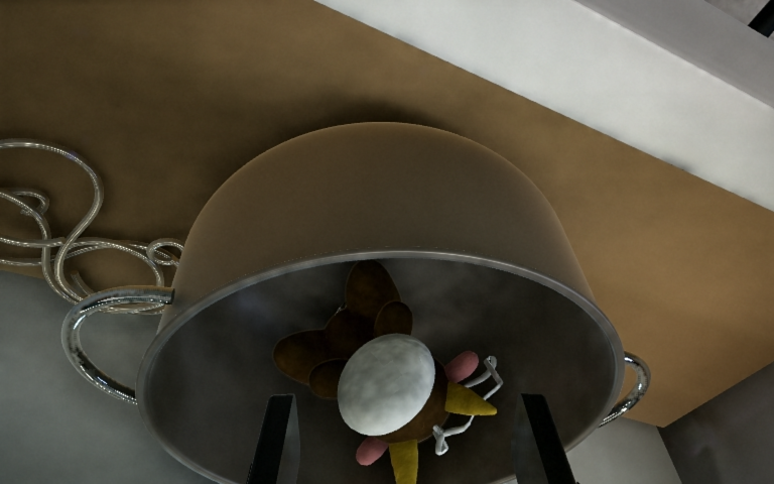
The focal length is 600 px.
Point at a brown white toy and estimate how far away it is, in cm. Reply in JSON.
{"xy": [387, 357], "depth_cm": 16.4}
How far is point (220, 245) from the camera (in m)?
0.125
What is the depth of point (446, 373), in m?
0.182
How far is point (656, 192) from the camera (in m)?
0.185
